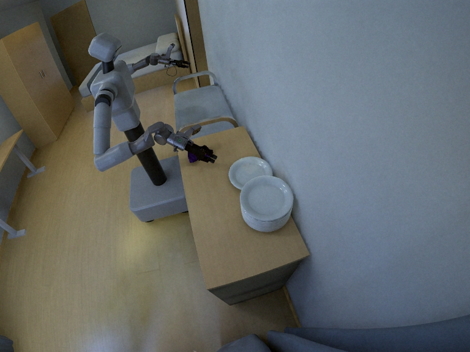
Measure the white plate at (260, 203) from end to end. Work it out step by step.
Physical size ~ 19.9 cm
Opposite edges: (239, 198), (293, 198)
Size in pixels = 293 - 239 = 54 px
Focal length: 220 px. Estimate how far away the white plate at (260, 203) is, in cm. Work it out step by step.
Distance = focal length * physical size / size in pixels = 220 * 19.9 / 54 = 81.1 cm
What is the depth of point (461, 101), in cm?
14.0
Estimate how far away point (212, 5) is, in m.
1.150
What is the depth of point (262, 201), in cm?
79.8
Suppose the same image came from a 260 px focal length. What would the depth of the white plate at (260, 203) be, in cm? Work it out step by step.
Distance = focal length * physical size / size in pixels = 260 * 19.9 / 54 = 95.8 cm
